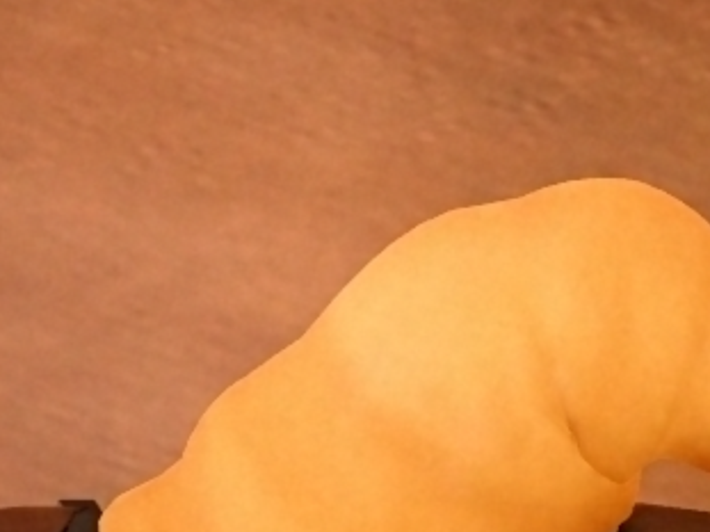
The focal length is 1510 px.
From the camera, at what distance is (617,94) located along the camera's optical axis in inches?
7.14

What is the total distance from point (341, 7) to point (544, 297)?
9.9 cm

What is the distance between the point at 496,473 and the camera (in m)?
0.088

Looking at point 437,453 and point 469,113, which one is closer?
point 437,453

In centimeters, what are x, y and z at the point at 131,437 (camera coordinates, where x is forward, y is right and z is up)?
(19.2, -2.8, -2.2)

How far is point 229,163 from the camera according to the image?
185 millimetres

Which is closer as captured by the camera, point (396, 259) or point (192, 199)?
point (396, 259)

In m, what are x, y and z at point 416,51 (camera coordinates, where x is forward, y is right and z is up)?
(0.181, 0.007, 0.025)

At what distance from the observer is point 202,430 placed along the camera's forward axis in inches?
3.81

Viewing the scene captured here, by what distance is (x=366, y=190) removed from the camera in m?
0.185

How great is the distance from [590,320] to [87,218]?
0.362 ft

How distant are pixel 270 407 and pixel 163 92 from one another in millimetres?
95

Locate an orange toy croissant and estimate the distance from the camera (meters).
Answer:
[446,496], 0.089 meters

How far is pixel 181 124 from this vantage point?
184 millimetres

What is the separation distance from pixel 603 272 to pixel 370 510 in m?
0.020

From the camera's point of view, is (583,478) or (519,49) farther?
(519,49)

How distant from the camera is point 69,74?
7.22 inches

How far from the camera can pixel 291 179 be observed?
0.185 meters
